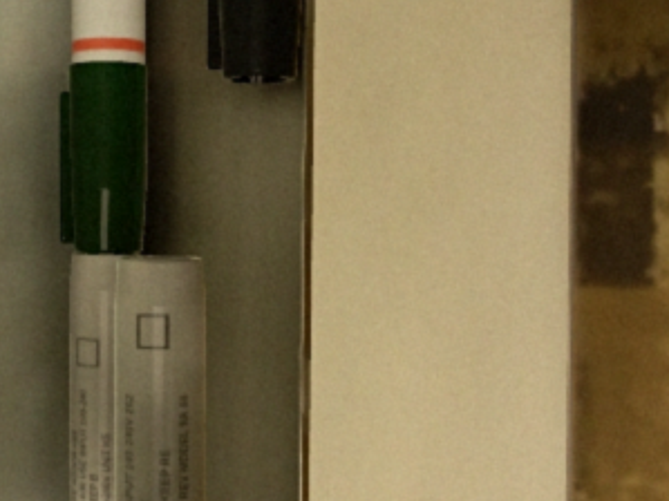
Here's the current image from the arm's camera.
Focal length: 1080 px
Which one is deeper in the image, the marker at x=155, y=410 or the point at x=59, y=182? The point at x=59, y=182.
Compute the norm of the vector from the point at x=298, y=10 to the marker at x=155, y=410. 8.6 cm.
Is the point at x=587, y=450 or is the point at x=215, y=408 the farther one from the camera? The point at x=587, y=450.
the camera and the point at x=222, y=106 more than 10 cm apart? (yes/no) Yes.
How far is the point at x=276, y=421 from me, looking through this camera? 23.3 cm.
